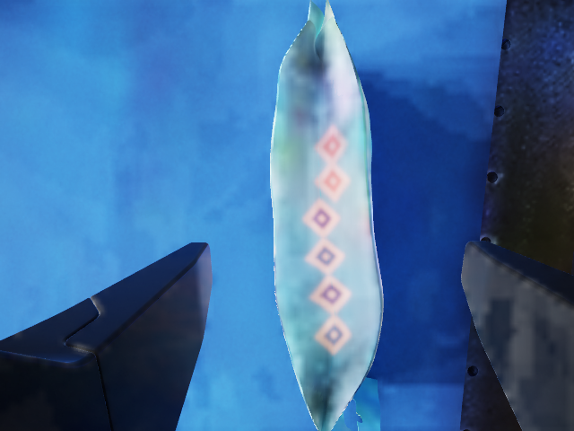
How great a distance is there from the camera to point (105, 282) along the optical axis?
0.229 meters

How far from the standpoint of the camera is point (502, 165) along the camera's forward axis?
22.3cm

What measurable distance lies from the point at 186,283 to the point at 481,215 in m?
0.171

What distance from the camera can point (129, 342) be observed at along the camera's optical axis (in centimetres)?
6.8

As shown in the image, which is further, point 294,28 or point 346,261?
point 294,28

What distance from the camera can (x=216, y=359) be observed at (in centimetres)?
22.8

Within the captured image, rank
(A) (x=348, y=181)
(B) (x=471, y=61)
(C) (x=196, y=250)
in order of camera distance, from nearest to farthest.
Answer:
(C) (x=196, y=250)
(A) (x=348, y=181)
(B) (x=471, y=61)

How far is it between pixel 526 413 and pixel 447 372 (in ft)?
0.489

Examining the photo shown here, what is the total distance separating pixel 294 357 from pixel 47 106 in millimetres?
165

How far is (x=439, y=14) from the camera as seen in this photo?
8.62 inches

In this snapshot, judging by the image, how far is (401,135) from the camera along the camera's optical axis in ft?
0.727

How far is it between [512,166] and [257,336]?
140mm

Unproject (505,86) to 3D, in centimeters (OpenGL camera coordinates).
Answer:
(9.9, 5.8, -22.2)

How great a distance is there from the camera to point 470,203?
222 mm

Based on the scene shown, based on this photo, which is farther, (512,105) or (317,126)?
(512,105)

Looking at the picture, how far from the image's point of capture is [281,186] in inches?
5.93

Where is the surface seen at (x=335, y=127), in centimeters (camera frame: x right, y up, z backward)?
(1.5, 2.7, -15.0)
